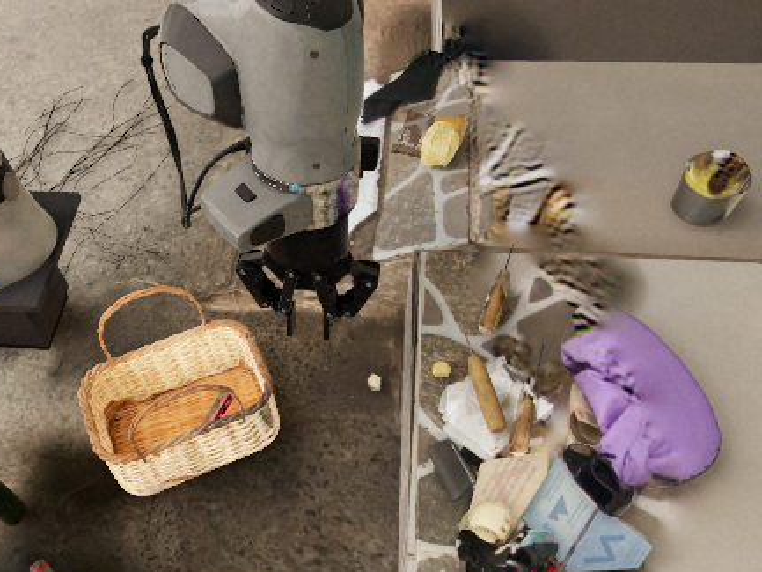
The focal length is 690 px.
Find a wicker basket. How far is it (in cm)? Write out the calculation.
Pixel: (178, 381)
Edges: (132, 292), (206, 471)
Span in pixels = sqrt((206 - 132)^2 + (471 - 292)^2) = 194 px
Actual span ≈ 25.6 cm
Depth = focal length * actual span / span in pixels = 690 * 25.6 / 194 = 91.1 cm
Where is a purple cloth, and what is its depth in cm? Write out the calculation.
Pixel: (641, 393)
Edges: (600, 302), (681, 483)
Span in pixels = sqrt((681 - 600)^2 + (483 - 302)^2) = 198 px
Actual span ≈ 21.5 cm
Depth = focal length * actual span / span in pixels = 690 * 21.5 / 198 = 74.9 cm
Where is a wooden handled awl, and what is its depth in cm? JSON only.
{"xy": [497, 423], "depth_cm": 74.3}
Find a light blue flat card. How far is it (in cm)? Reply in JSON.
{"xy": [622, 551], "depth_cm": 68.7}
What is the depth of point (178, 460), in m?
0.866
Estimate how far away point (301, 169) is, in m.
0.518
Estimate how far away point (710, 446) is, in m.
0.704
